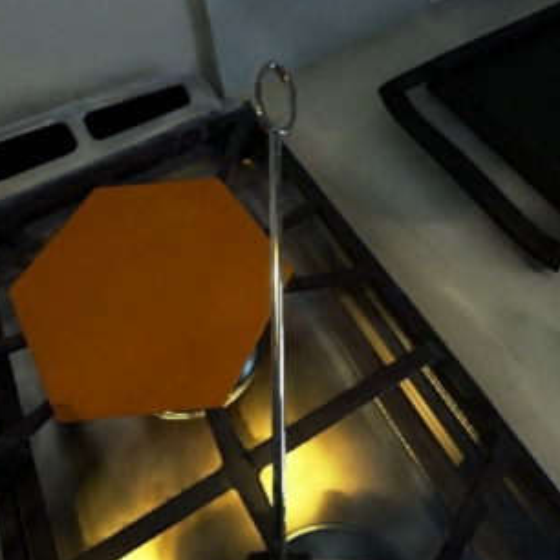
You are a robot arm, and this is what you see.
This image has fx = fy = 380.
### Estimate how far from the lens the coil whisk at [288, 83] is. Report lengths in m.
Around 0.106 metres

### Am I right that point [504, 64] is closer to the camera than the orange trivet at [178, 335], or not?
Nope

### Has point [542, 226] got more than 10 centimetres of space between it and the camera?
Yep

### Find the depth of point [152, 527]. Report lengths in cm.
Around 20.3 centimetres

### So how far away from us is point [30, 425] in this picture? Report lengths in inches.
Around 8.9 inches

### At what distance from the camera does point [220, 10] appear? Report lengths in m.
Around 0.324 metres

